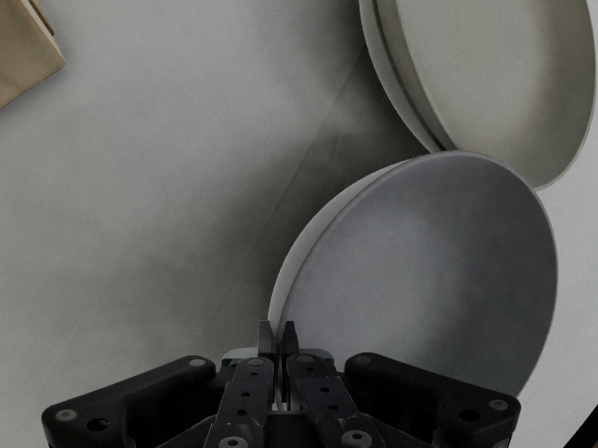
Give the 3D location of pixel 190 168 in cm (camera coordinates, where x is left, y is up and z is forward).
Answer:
(5.4, 2.7, 20.2)

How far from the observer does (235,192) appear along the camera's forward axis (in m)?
0.212

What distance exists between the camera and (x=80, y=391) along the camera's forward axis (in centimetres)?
19.5

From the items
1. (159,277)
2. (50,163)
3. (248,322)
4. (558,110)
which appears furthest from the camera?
(558,110)

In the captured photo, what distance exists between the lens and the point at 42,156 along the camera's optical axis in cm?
17.4

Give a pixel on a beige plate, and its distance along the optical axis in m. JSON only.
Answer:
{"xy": [526, 99], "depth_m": 0.271}

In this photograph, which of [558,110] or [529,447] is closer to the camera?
[558,110]

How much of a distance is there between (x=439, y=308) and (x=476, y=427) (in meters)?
0.174

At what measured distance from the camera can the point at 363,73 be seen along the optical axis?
0.230 meters

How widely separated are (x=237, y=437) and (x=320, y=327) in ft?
0.501

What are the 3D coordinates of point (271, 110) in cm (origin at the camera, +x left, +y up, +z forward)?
(1.4, 5.9, 21.3)

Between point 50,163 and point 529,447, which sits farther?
point 529,447

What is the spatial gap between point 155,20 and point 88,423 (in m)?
0.183

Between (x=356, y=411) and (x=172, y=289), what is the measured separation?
13.6cm

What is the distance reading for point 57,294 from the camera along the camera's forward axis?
186 mm

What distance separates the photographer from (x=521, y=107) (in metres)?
0.269

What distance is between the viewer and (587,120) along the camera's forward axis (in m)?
0.254

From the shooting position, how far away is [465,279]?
255 millimetres
